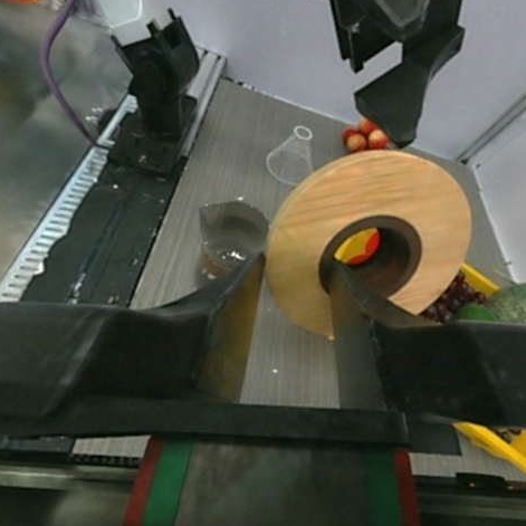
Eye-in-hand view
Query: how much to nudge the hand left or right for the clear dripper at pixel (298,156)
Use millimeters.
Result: Left: 14 millimeters
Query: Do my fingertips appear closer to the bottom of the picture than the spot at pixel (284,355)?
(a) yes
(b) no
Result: b
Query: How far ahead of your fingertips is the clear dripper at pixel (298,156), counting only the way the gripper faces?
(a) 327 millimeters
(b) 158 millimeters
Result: a
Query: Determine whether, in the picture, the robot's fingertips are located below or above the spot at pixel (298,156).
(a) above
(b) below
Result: b
